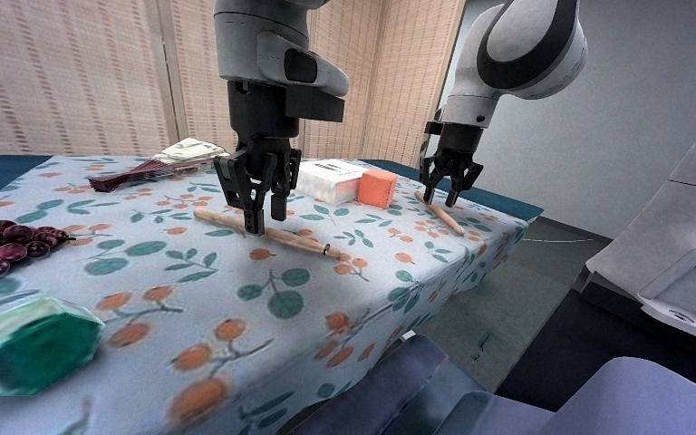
Which is closer to the camera if you compare the green block at (x=72, y=347) and the wooden rod at (x=274, y=236)? -> The green block.
Estimate how far from the lens the product box at (x=345, y=192) is. Round it. -> 48 centimetres.
Edge to edge, how wide is the orange block at (x=378, y=196)? Round it. -> 8 centimetres.
So how far away from us is the orange block at (x=378, y=196) in this picture? Round it. -> 48 centimetres.
